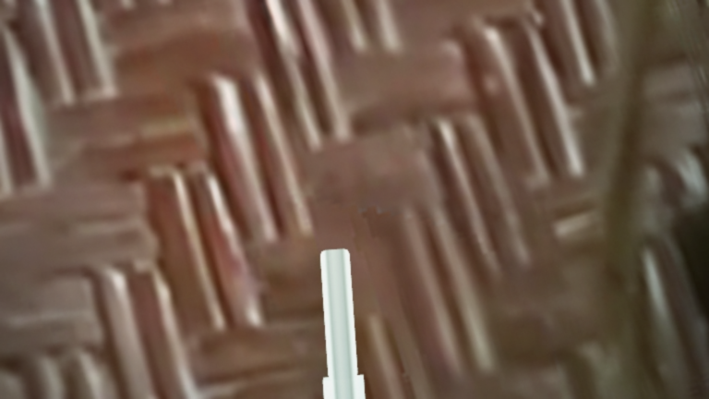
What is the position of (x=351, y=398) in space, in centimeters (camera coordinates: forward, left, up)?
(10.6, 0.1, -3.7)

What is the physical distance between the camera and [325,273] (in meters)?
0.11

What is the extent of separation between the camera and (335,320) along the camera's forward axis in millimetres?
107

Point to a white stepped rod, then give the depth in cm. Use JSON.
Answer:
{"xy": [342, 340], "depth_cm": 10.7}

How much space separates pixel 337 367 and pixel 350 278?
0.054 feet

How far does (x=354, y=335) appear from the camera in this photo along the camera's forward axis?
0.11 m

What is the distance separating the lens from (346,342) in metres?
0.11

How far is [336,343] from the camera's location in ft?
0.35

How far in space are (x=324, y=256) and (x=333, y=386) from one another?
24mm

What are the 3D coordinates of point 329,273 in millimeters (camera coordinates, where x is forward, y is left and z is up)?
(108, 5, -14)

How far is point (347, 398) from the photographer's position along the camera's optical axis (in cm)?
10.6

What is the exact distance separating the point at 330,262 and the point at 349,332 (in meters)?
0.01

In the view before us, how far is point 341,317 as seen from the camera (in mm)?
107

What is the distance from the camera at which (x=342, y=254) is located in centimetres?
10.8
